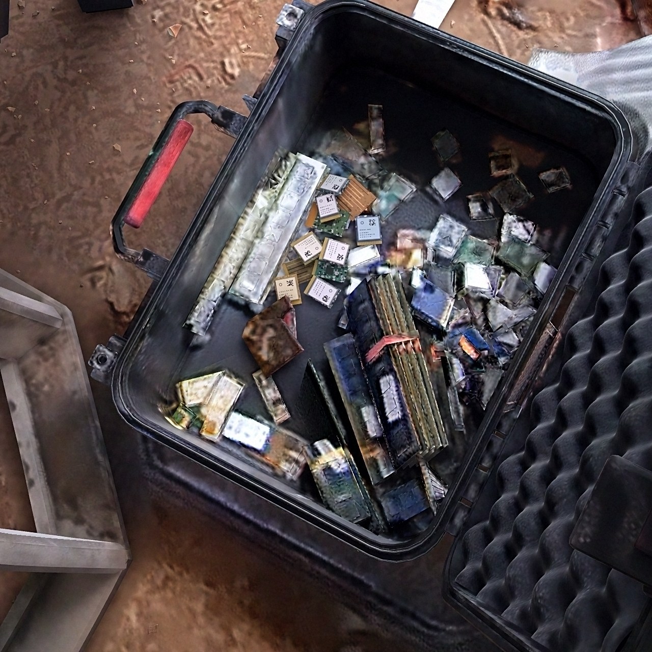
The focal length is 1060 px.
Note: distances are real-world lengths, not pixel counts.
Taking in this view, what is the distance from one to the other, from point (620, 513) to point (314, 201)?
0.482 metres

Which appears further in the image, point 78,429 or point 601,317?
point 78,429

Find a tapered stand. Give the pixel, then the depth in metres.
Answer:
[33, 347], 0.838 metres

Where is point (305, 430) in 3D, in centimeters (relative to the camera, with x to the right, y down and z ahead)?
(-1.6, 8.1, 82.6)

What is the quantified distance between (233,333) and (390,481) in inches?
6.77

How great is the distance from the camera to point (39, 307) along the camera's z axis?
2.654 feet

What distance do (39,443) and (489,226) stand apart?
1.275ft

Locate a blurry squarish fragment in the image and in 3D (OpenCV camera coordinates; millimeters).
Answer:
(406, 260), at (63, -52, 837)

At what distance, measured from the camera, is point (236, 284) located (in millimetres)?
844

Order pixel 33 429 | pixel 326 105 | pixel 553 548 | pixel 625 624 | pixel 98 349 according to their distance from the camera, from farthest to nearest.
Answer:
pixel 326 105 > pixel 33 429 > pixel 98 349 > pixel 553 548 > pixel 625 624

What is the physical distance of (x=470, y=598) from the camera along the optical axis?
0.638 m

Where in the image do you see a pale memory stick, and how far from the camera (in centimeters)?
(279, 193), 85.3 centimeters

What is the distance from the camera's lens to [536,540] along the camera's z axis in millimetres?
606

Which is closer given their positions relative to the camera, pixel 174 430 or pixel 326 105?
pixel 174 430

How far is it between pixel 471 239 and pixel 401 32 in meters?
0.166

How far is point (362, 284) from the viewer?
0.805 metres

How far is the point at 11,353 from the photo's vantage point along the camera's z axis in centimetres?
81.9

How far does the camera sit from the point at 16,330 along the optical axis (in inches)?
31.09

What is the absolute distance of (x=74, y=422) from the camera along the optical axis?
32.45 inches

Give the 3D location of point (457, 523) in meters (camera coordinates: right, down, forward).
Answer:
(0.087, 0.130, 0.697)
